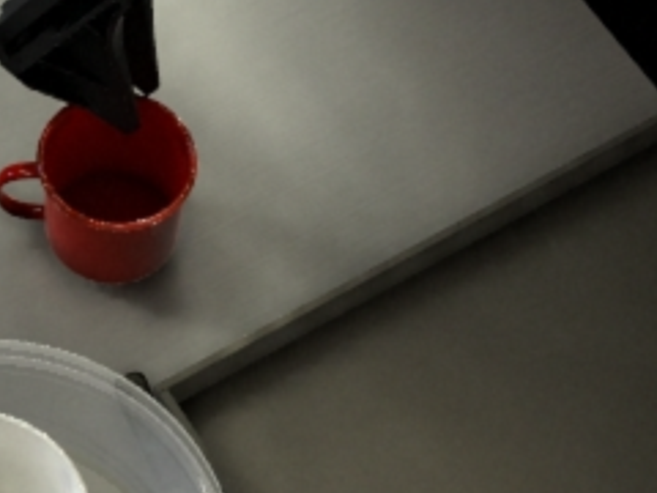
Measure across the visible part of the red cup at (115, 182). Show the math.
Actual size ≈ 10.7 cm
Opposite edges: (52, 246), (180, 117)
Size in pixels = √((180 - 52)² + (246 - 117)²) = 182 px
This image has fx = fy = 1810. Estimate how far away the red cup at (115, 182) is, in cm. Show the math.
Depth = focal length × actual size / size in pixels = 1810 × 10.7 / 182 = 106.4 cm
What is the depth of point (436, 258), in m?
1.088
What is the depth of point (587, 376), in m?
1.070
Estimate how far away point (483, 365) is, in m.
1.068
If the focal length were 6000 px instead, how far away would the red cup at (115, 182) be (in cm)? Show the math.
Depth = focal length × actual size / size in pixels = 6000 × 10.7 / 182 = 352.7 cm
